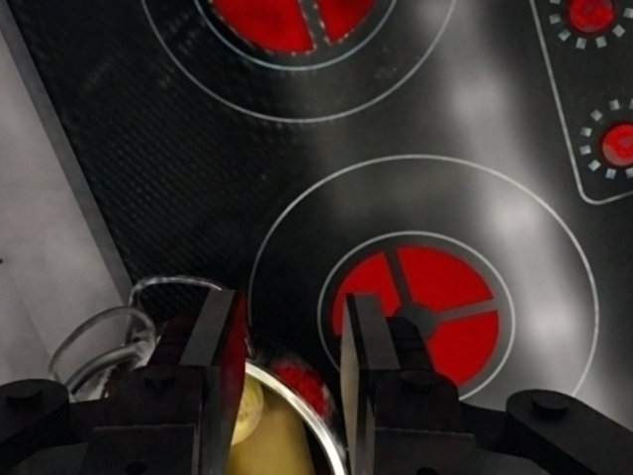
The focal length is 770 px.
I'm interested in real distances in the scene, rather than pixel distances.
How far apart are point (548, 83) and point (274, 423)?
0.125 meters

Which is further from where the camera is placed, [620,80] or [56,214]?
[56,214]

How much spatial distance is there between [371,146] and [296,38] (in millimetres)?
37

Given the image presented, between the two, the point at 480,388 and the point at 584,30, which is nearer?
the point at 584,30

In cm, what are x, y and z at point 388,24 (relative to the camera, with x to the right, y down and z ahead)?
(2.0, -5.8, 21.1)

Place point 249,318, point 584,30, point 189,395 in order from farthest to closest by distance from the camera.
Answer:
1. point 249,318
2. point 584,30
3. point 189,395

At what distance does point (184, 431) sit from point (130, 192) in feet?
0.527

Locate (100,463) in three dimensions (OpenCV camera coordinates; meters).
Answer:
(-0.024, 0.025, 0.085)

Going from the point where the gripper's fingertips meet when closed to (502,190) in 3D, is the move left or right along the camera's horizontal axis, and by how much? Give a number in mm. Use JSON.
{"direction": "right", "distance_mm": 58}

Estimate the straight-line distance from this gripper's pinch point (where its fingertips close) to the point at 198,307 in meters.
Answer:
0.104

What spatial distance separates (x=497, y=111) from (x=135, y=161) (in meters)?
0.109

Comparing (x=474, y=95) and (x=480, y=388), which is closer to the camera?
(x=474, y=95)

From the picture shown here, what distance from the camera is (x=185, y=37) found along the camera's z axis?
8.76 inches

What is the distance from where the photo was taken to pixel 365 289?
9.41 inches

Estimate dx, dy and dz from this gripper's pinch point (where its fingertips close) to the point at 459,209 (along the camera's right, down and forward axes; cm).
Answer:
(4.6, -3.0, 7.1)

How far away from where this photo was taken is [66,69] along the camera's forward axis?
0.233 metres

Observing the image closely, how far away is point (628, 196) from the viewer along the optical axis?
215 millimetres

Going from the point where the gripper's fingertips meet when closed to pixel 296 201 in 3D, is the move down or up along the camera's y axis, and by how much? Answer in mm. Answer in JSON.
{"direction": "up", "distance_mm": 33}

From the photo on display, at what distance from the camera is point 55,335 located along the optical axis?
0.890ft

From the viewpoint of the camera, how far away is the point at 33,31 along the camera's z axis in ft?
0.756

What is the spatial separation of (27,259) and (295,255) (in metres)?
0.094

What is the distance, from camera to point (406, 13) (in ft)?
0.687

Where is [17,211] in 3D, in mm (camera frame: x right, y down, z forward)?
(-99, -9, 257)

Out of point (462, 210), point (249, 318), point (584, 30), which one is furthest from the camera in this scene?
point (249, 318)

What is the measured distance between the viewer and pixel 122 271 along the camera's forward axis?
0.828ft

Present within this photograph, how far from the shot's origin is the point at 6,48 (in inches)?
9.38

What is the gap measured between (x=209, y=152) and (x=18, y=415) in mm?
138
